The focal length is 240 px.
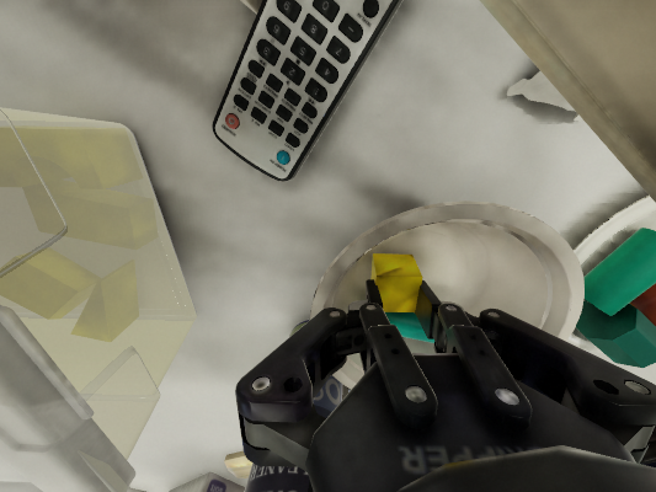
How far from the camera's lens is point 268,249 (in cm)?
19.3

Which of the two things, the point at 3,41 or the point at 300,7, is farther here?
the point at 3,41

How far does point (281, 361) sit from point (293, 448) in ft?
0.08

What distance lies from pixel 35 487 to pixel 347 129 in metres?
0.24

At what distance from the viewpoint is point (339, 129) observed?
14.9 cm

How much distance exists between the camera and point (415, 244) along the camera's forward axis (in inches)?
6.78

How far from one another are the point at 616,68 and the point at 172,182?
20.4 centimetres

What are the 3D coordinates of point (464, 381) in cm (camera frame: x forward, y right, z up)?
(7.7, 4.6, -4.5)

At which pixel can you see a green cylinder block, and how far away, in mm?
(644, 260), 140 mm

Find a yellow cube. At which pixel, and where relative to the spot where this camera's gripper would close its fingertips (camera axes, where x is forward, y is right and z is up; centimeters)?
(393, 271), offset (-1.2, -0.4, 1.6)

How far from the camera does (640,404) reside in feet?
0.21

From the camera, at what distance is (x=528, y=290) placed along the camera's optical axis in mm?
144

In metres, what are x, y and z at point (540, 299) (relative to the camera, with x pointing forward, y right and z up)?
(0.137, 0.130, -0.032)

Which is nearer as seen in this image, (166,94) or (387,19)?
(387,19)

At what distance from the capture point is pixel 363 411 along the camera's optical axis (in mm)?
70

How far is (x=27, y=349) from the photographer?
9.3 cm

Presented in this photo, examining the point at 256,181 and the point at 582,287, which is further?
the point at 256,181

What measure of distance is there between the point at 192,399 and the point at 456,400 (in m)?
0.32

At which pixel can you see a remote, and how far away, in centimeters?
[264, 119], 13.1 centimeters

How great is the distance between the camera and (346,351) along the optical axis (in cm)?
11.8
